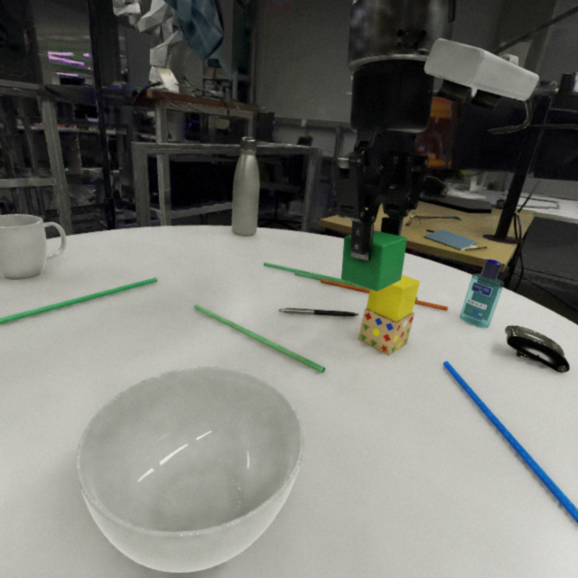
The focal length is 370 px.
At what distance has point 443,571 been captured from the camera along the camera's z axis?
0.887 feet

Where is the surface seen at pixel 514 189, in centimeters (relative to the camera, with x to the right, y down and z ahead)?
(73.3, -32.5, 120.4)

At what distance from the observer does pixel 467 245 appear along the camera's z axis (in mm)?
1143

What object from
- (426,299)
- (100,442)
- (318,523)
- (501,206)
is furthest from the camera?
(501,206)

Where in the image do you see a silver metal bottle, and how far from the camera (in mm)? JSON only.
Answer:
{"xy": [250, 182], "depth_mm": 955}

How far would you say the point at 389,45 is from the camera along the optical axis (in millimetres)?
301

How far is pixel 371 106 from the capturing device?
0.328 meters

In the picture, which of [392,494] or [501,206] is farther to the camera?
[501,206]

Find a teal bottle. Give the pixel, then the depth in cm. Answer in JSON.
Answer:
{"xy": [488, 299], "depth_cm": 61.6}

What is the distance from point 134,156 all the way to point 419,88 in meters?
1.485

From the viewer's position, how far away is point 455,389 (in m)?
0.472

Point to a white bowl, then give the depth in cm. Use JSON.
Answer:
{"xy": [160, 464], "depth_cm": 31.3}

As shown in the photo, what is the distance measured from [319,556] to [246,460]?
91 millimetres

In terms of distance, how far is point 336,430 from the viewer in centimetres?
38.9

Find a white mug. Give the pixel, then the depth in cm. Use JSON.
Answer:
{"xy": [28, 240], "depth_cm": 62.0}

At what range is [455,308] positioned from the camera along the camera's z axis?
0.706 m

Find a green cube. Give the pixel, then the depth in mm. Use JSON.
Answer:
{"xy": [391, 256], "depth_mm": 385}

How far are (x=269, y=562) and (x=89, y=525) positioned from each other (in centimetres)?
13.7

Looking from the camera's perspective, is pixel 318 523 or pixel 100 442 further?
pixel 318 523

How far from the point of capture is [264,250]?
92.2cm

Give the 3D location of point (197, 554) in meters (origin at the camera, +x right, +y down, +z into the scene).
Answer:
(-0.051, 0.149, 0.208)

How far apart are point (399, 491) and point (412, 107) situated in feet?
1.107

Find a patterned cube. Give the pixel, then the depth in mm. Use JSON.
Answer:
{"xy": [373, 329], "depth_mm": 537}
